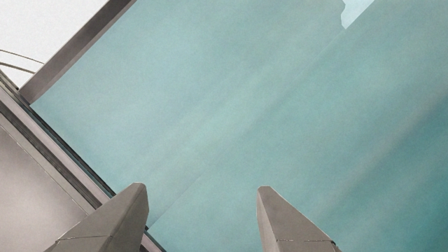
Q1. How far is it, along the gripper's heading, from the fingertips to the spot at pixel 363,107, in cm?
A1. 16.0 cm.

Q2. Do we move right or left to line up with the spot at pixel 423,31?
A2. Right.

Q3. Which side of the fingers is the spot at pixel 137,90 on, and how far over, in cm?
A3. Left by 5.8 cm.

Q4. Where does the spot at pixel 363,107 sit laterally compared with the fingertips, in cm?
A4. Right by 10.7 cm.

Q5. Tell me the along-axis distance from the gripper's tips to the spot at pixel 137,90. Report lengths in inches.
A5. 6.7 in.

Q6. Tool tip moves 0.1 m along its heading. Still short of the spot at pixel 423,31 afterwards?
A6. Yes.

